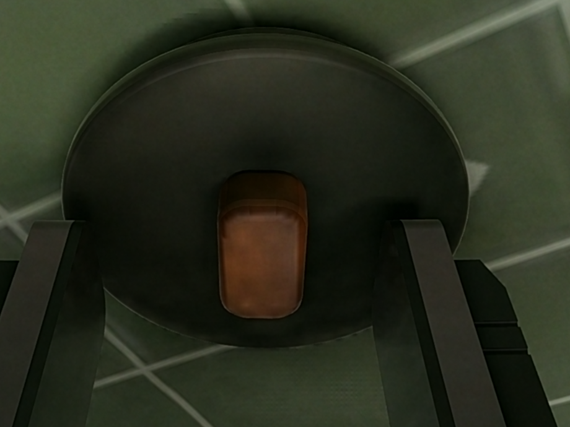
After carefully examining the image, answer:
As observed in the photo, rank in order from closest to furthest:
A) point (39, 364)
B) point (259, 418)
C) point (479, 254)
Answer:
1. point (39, 364)
2. point (479, 254)
3. point (259, 418)

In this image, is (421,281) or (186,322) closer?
(421,281)

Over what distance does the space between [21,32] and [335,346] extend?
8.6 centimetres

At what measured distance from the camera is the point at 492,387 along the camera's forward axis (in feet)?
0.264

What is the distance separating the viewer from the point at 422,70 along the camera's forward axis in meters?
0.111

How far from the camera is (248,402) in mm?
167

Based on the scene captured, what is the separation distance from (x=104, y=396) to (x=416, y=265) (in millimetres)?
96

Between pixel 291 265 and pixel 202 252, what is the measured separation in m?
0.017

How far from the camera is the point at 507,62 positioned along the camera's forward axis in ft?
0.361

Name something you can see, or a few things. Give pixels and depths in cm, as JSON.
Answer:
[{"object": "dark pot lid", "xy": [246, 230], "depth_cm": 9.8}]

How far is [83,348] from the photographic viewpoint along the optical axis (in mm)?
98

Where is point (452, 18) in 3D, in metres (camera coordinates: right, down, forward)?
(0.023, -0.027, 0.105)

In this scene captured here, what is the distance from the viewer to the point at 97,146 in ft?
0.329

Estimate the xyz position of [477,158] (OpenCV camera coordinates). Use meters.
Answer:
(0.030, -0.009, 0.122)

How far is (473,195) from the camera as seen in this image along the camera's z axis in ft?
0.417

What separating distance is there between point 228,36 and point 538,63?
4.7cm

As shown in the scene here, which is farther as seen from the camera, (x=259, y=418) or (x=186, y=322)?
(x=259, y=418)

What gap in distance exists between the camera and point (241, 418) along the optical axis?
171 millimetres
